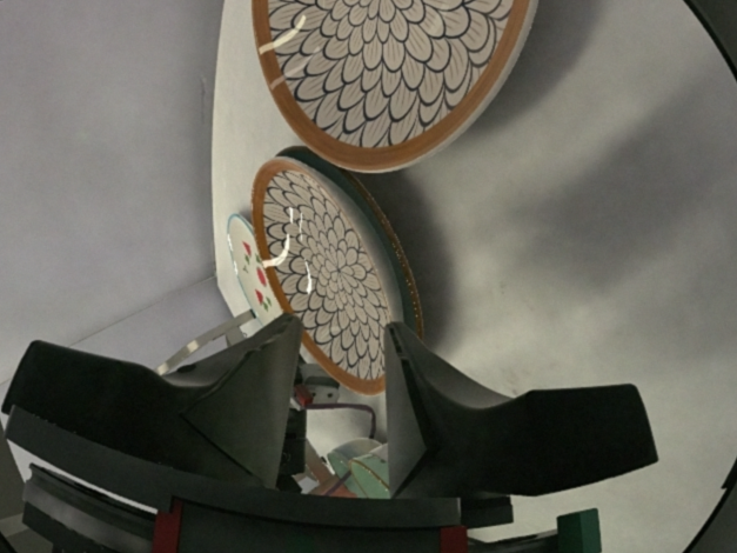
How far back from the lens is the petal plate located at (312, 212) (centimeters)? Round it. The camera is 28cm from the petal plate located at (312, 212).
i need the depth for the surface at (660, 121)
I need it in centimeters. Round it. 8cm from the camera.
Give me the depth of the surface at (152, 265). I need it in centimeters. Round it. Somewhere near 75cm.
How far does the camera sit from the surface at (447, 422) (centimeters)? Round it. Around 6cm.
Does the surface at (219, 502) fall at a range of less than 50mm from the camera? yes
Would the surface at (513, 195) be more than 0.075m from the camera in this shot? yes
